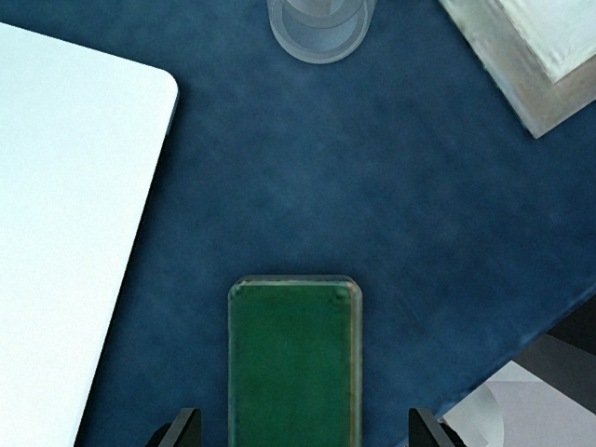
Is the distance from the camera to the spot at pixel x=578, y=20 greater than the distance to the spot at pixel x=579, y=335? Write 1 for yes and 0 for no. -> 0
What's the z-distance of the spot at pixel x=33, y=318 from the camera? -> 17.1 centimetres
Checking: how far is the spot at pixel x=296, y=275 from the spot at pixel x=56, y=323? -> 13.9 centimetres
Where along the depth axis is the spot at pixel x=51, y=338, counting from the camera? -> 17.1 centimetres
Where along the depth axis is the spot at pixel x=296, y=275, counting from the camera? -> 18.3 centimetres
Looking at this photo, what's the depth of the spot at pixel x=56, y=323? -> 17.1 centimetres
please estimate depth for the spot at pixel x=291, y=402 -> 16.5 centimetres
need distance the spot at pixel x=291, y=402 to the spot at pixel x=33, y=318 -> 15.3 centimetres
